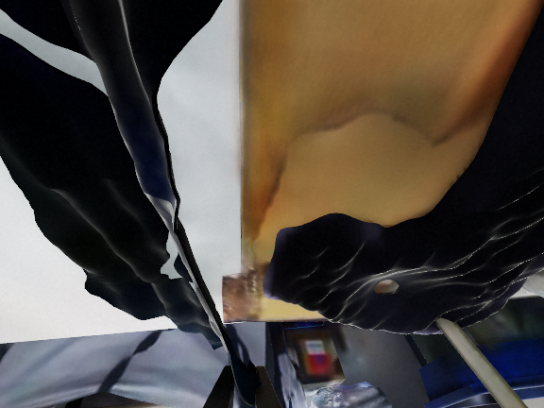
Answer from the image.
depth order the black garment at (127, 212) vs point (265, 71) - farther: black garment at (127, 212)
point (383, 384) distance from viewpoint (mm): 1328
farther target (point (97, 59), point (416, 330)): point (416, 330)
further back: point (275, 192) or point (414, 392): point (414, 392)
